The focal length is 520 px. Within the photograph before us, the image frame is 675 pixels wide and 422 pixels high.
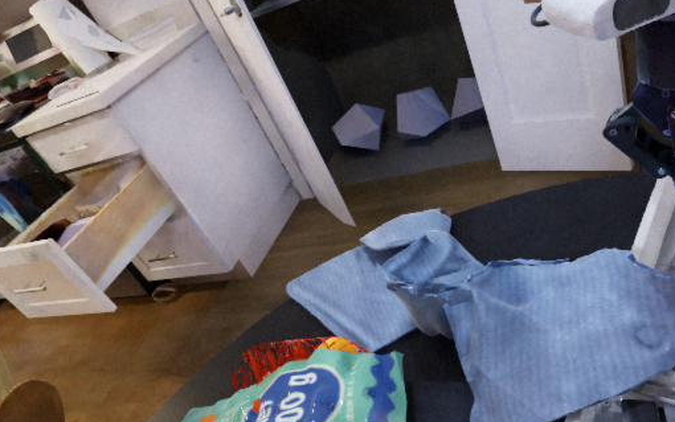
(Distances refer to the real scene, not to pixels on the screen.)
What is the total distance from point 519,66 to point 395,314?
1.385m

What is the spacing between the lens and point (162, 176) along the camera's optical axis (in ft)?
6.073

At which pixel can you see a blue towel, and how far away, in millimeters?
(503, 316), 398 millimeters

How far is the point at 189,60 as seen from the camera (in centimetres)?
206.0

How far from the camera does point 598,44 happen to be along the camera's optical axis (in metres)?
1.506

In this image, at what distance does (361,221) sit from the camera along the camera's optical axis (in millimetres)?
2162

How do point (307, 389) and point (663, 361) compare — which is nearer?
point (663, 361)

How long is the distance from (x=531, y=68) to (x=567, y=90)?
13.4 cm

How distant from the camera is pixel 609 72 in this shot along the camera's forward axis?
5.037 feet

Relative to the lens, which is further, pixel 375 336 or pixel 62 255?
pixel 62 255

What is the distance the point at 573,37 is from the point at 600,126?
303mm

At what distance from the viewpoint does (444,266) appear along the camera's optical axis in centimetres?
51.6

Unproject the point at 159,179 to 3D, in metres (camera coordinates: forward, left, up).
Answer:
(1.864, 0.613, 0.103)

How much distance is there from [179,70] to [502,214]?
1.667 meters

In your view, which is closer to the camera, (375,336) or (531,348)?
(531,348)

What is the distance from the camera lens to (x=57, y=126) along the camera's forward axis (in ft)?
6.118

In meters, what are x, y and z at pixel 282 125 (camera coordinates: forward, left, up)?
(2.181, 0.217, 0.344)

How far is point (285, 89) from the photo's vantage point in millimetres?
1824
